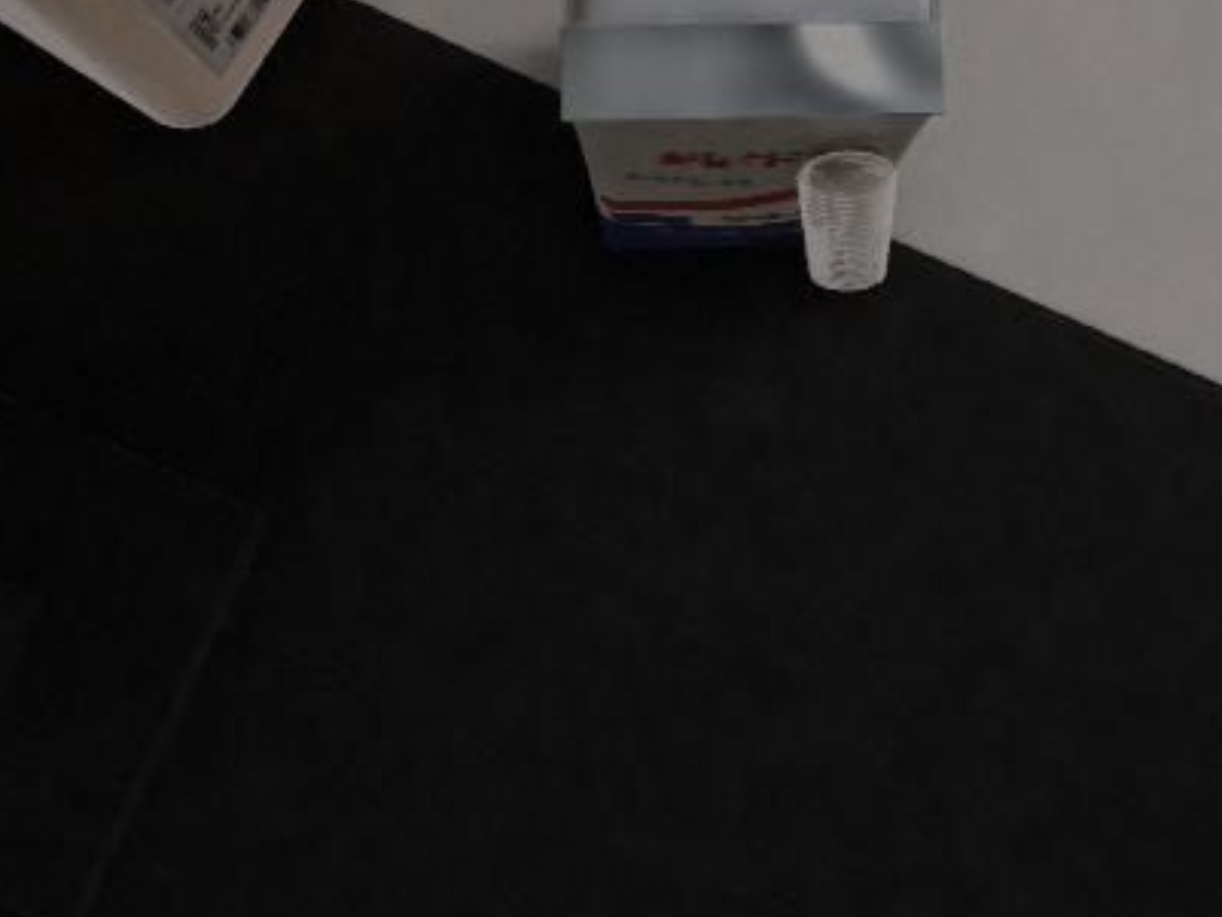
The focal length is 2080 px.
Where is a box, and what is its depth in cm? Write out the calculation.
Location: (696, 41)
Edges: (561, 22), (941, 16)
Size in the image = sqrt((941 - 561)^2 + (22 - 16)^2) = 380 px
True size: about 4.3 cm
Depth = focal length * true size / size in the image = 2080 * 4.3 / 380 = 23.5 cm
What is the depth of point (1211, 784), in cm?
32.6
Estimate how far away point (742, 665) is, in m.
0.33
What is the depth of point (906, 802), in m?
0.33
